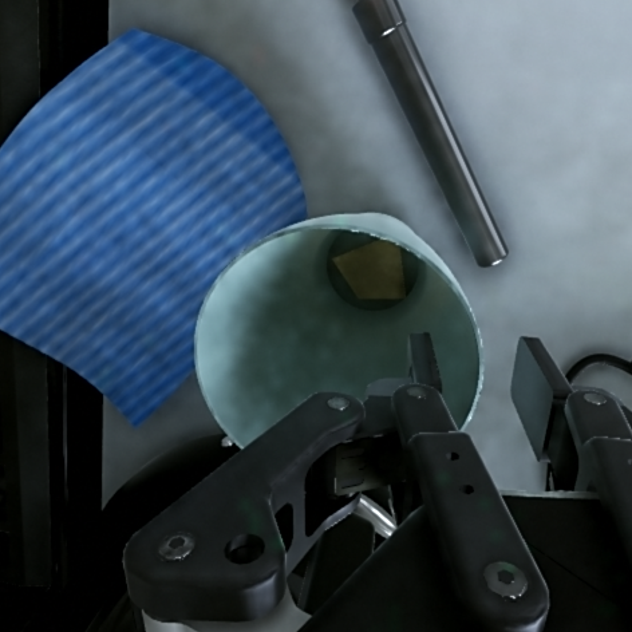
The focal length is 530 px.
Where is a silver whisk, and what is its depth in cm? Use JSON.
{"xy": [397, 50], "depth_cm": 21.9}
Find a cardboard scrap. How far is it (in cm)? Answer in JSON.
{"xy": [383, 263], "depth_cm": 27.2}
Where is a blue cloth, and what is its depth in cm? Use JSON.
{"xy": [78, 172], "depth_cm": 24.0}
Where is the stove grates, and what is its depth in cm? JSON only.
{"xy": [26, 439], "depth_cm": 30.1}
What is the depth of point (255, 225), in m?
0.265
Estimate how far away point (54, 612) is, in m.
0.333
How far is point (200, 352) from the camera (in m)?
0.165
